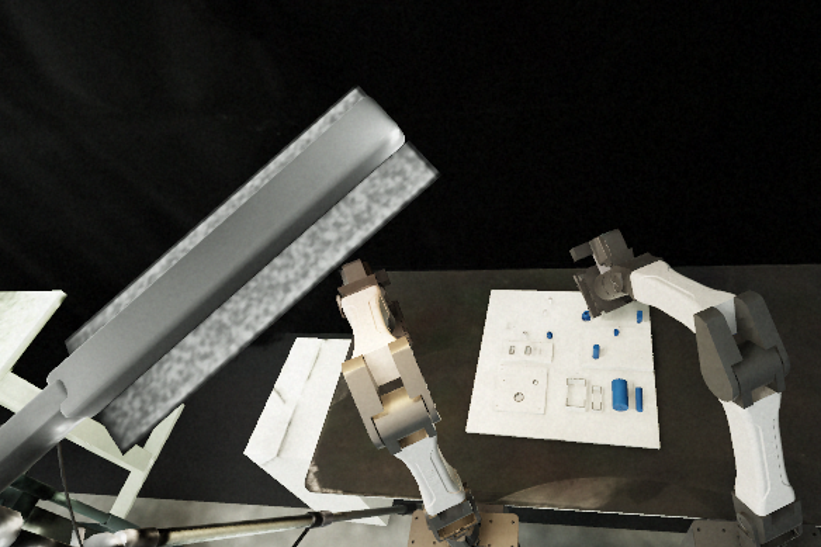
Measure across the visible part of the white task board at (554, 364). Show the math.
Actual span: about 38.2 cm
Edge pixels: (479, 358), (653, 373)
Span in pixels = sqrt((653 - 479)^2 + (373 - 358)^2) = 175 px
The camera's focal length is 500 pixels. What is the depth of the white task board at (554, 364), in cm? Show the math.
Distance = focal length * actual span / span in pixels = 500 * 38.2 / 175 = 109.1 cm
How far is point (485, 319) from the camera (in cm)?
123.1
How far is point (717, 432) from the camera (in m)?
0.968
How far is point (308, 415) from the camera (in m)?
1.337
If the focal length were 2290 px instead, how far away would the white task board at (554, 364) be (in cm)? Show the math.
Distance = focal length * actual span / span in pixels = 2290 * 38.2 / 175 = 499.9 cm
